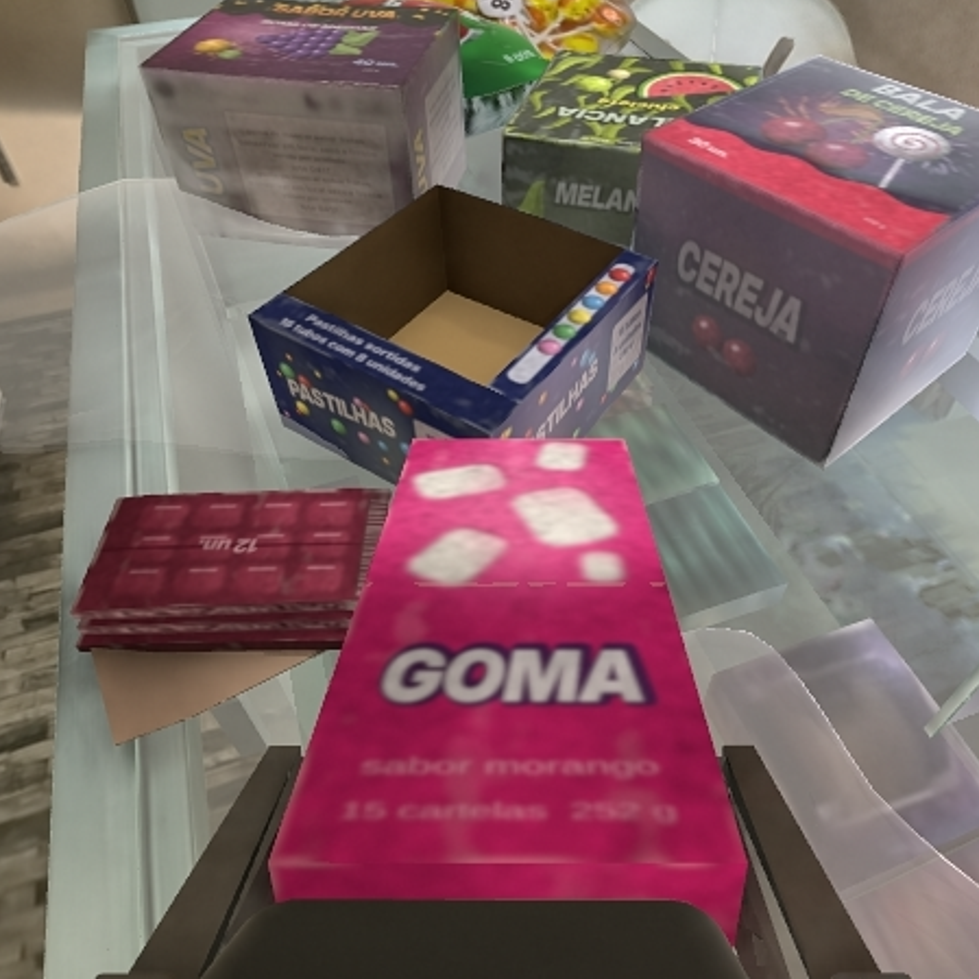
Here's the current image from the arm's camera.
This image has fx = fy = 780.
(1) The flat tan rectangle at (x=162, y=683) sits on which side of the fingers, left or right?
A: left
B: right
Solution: A
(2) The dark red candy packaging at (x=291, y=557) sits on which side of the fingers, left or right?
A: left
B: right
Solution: A
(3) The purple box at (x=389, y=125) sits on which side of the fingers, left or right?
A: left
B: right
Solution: A
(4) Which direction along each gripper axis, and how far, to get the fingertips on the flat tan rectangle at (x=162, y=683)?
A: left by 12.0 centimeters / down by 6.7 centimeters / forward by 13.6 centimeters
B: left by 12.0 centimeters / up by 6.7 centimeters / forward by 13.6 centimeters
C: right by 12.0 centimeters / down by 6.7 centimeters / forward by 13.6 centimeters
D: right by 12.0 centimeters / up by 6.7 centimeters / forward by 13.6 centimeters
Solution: A
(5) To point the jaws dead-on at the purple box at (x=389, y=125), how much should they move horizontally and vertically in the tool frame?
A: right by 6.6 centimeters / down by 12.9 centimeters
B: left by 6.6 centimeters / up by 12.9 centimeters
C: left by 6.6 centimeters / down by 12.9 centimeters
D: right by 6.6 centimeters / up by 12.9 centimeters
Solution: B
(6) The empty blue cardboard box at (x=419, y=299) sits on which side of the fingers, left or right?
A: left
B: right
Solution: A
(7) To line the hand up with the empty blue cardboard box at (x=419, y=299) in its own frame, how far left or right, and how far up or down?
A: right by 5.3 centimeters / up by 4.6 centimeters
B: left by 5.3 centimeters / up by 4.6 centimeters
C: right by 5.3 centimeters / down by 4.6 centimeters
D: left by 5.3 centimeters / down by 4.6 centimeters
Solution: B
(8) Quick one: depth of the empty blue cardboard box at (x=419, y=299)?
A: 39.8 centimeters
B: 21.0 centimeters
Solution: A
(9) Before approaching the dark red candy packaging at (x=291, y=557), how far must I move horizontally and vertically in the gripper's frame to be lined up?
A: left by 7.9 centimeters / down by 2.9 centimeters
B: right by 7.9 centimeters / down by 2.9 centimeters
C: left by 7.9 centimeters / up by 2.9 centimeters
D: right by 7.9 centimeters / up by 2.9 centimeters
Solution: A
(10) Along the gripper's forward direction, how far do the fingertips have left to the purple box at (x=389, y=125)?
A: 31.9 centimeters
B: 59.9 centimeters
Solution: A
